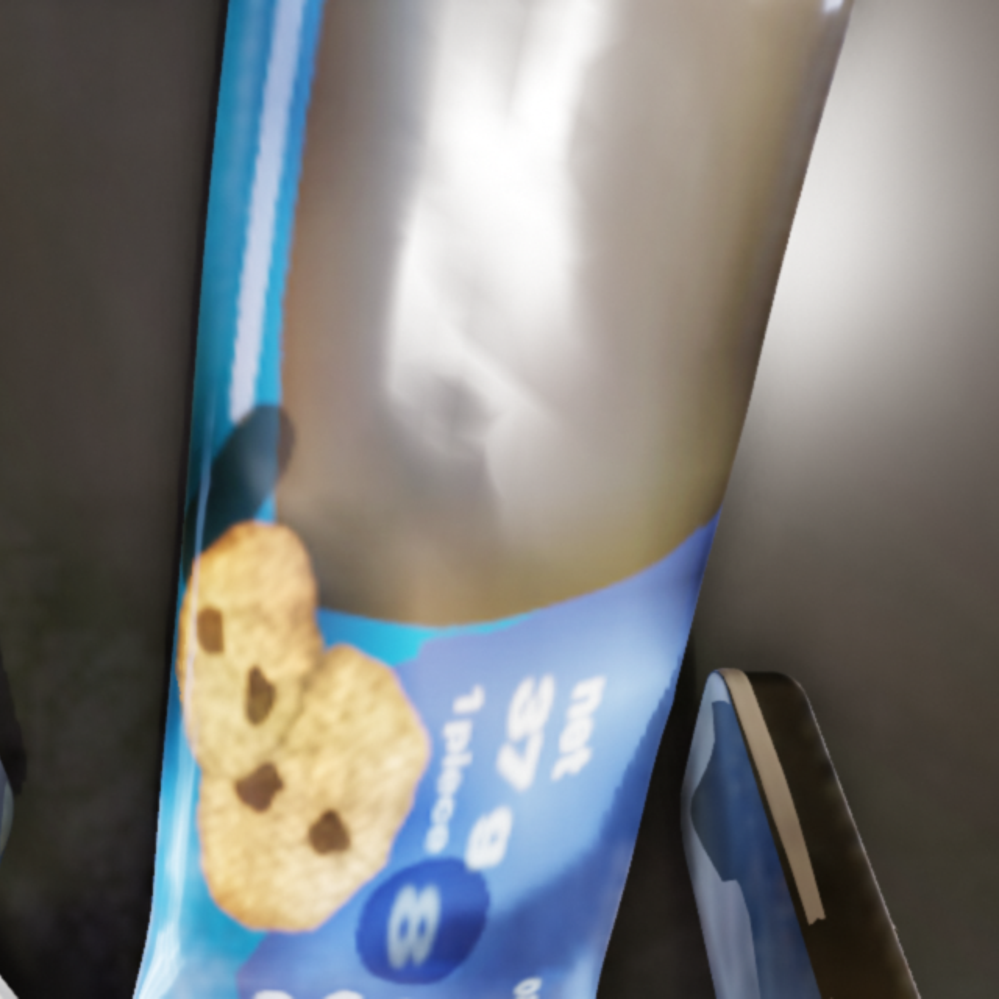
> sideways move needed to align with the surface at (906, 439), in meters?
0.051 m to the right
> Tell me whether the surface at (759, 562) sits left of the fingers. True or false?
False
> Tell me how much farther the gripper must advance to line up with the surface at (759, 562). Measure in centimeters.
1.1 cm
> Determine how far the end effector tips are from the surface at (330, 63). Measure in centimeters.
5.3 cm
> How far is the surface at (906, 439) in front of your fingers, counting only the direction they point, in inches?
0.6 in
